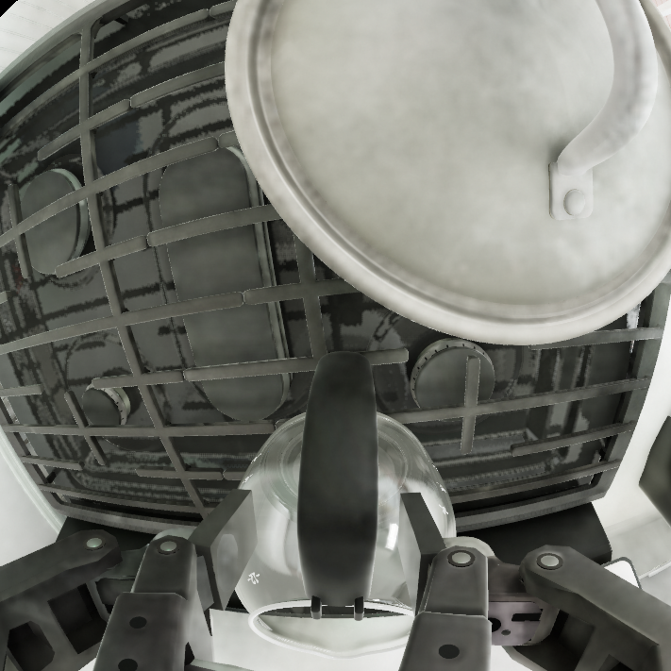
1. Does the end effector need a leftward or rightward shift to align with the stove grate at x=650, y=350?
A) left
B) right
B
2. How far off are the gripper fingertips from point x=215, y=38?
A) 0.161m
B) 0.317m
B
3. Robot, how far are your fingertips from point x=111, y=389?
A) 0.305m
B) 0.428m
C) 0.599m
A
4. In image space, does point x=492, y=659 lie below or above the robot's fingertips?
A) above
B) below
B
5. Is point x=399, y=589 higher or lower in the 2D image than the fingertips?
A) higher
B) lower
B
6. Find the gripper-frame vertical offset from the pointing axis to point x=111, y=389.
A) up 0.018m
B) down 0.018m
A
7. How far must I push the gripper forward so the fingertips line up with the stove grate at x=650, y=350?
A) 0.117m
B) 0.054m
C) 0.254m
A
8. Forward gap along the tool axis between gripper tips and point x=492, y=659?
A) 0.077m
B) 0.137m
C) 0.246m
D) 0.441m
A
